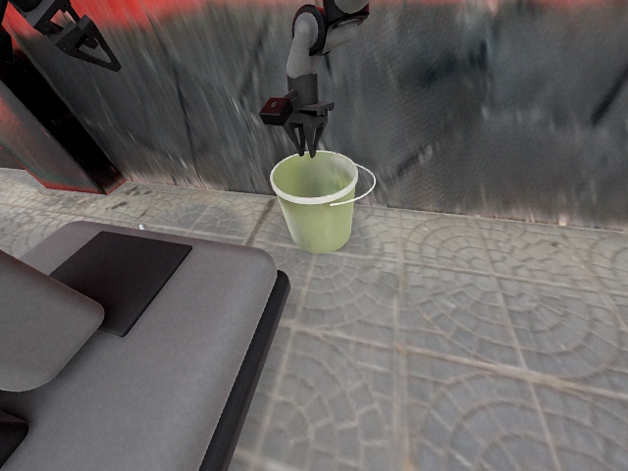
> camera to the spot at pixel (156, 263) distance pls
approx. 343 mm
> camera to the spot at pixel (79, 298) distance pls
approx. 243 mm
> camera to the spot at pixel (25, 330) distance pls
approx. 200 mm
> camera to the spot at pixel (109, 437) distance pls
approx. 211 mm
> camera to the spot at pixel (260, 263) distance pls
approx. 348 mm
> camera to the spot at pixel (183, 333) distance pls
approx. 274 mm
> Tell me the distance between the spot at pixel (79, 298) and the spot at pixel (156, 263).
approx. 105 mm
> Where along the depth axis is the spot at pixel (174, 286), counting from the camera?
approx. 321 mm
